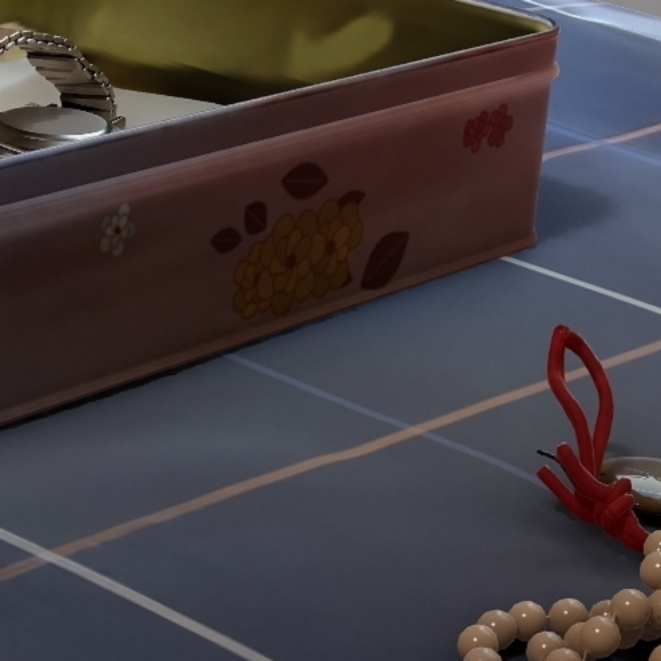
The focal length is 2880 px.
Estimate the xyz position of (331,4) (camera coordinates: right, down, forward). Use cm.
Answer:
(0.0, -7.6, 67.2)

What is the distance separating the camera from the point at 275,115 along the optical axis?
0.551 metres

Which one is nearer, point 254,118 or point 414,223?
point 254,118

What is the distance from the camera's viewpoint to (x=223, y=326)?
557 millimetres

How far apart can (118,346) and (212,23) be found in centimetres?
18.0

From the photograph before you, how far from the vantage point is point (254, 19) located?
687 millimetres

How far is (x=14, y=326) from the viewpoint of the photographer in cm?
50.7

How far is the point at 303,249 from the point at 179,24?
14.7 cm

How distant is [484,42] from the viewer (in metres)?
0.648

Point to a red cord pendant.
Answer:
(594, 478)

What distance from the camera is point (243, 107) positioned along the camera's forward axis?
542 millimetres

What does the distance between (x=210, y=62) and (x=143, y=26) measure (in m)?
0.022

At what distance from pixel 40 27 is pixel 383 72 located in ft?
0.546

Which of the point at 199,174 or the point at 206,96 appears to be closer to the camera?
the point at 199,174

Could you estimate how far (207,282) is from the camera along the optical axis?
54.9cm

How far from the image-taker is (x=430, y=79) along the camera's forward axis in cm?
59.0

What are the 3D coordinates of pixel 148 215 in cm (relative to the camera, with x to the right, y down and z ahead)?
(-3.3, -2.1, 52.9)

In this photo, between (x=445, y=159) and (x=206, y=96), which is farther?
(x=206, y=96)
